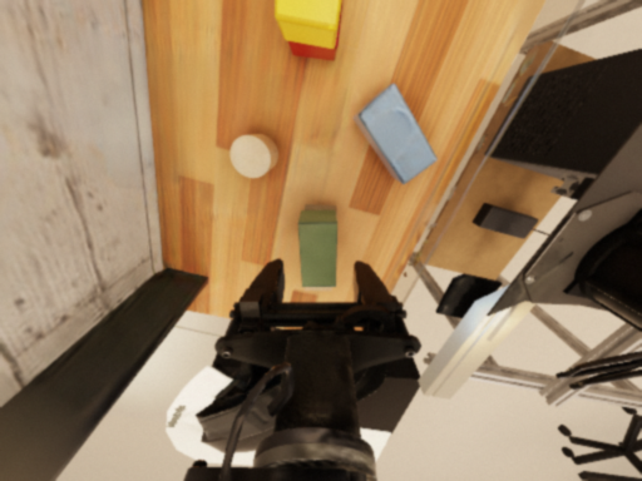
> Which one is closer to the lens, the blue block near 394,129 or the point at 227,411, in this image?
The blue block near 394,129.
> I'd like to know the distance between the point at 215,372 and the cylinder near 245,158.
Around 15.8in.
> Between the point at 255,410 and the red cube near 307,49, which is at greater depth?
The point at 255,410.
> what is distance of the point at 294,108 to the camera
Around 6.5in.
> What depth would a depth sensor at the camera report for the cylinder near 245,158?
Around 6.0in.
